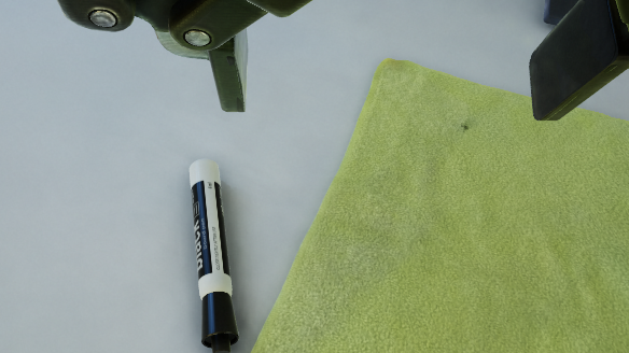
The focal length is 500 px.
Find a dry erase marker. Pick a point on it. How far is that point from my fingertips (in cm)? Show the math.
Where the fingertips would meet: pixel (380, 107), depth ≈ 16.2 cm
Dry erase marker: pixel (210, 282), depth ≈ 25.3 cm
Ahead = object depth - fingertip depth = 25.3 - 16.2 = 9.1 cm
Right of the fingertips ≈ -6.7 cm
Down from the fingertips ≈ 6.9 cm
Total distance = √(ahead² + right² + down²) = √(9.1² + (-6.7)² + 6.9²) = 13.2 cm
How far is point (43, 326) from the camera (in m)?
0.249
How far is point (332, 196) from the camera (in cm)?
31.5
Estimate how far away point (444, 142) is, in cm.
35.6
